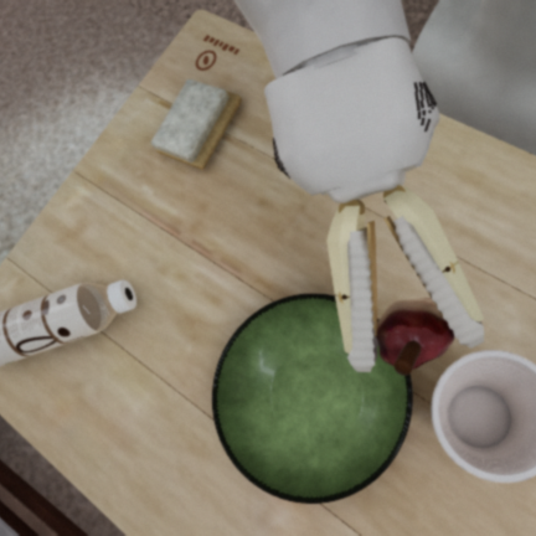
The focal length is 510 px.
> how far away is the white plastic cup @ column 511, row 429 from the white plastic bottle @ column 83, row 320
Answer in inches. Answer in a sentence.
A straight line from the white plastic bottle @ column 83, row 320 to the white plastic cup @ column 511, row 429 would be 18.7 in long.
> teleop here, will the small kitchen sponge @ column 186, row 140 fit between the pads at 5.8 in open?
Yes.
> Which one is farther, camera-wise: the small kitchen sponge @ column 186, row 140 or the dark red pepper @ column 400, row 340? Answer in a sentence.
Of the small kitchen sponge @ column 186, row 140 and the dark red pepper @ column 400, row 340, the one with the larger depth is the small kitchen sponge.
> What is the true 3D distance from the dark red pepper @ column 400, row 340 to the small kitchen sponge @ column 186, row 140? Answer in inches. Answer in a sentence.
The dark red pepper @ column 400, row 340 and the small kitchen sponge @ column 186, row 140 are 18.5 in apart.
